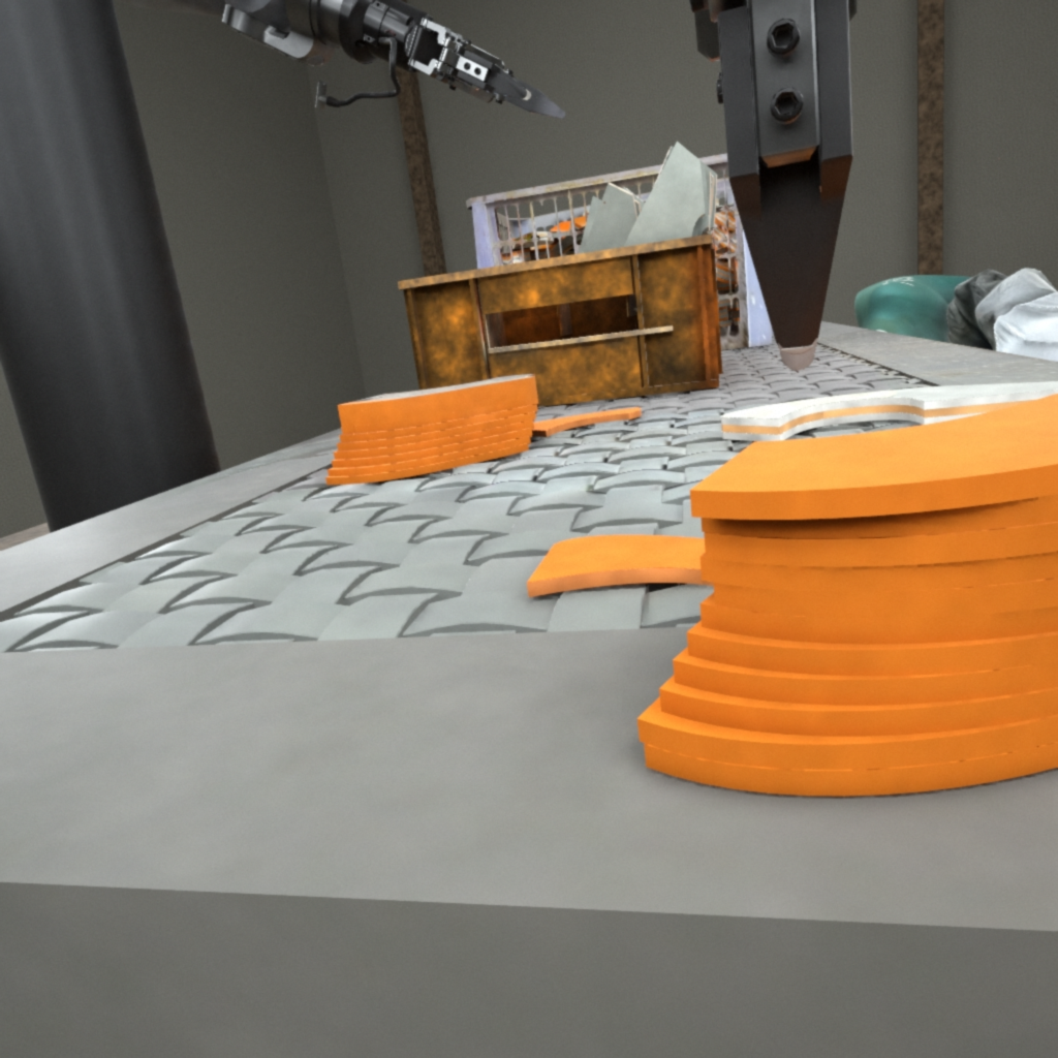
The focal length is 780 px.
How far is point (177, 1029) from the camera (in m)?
0.130
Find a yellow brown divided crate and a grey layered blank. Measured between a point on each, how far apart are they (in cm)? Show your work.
Yellow brown divided crate: pixel (655, 348), depth ≈ 69.2 cm
Grey layered blank: pixel (681, 193), depth ≈ 66.8 cm
Gap in the image plane ≈ 12.8 cm
Depth gap = 69.2 - 66.8 = 2.4 cm
Straight-line distance = √(gap in the image plane² + depth gap²) = √(12.8² + 2.4²) = 13.0 cm
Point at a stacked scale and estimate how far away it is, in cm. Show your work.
Location: (506, 383)
Opposite edges: (337, 408), (535, 379)
Apparent span = √((535 - 337)² + (408 - 379)²) = 200 px
Physical span ≈ 12.4 cm
Depth = focal length · physical span / apparent span = 780 · 12.4 / 200 = 48.4 cm
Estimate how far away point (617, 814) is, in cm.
12.5
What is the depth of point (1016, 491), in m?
0.111
